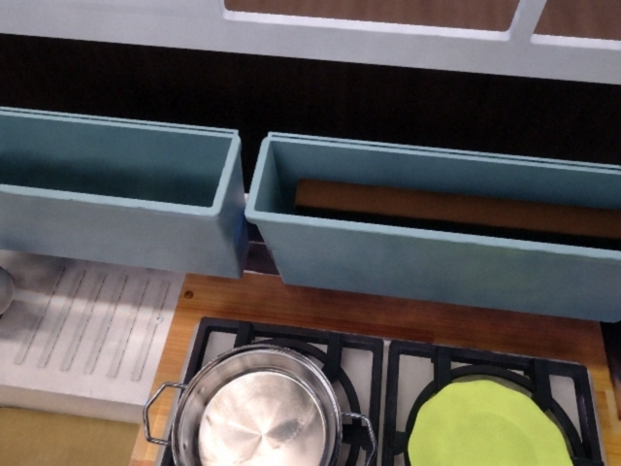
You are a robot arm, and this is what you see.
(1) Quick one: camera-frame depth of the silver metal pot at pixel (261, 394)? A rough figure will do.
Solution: Approx. 32 cm
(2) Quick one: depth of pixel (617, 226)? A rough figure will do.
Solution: Approx. 26 cm
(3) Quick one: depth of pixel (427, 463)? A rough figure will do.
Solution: Approx. 29 cm
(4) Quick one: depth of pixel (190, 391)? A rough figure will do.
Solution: Approx. 30 cm
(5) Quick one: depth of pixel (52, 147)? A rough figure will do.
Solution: Approx. 29 cm
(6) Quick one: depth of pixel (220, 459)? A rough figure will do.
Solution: Approx. 30 cm
